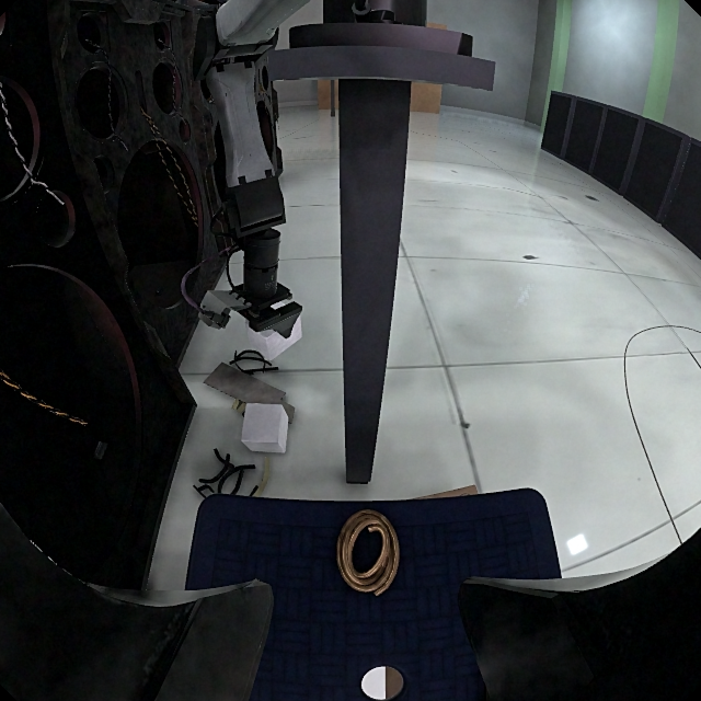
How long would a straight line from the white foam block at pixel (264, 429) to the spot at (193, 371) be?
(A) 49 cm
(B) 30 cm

B

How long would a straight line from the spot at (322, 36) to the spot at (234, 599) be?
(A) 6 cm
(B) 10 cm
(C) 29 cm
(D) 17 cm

D

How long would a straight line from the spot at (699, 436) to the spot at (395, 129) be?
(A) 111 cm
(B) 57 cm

A

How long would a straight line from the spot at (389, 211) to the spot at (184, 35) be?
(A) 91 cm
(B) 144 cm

A

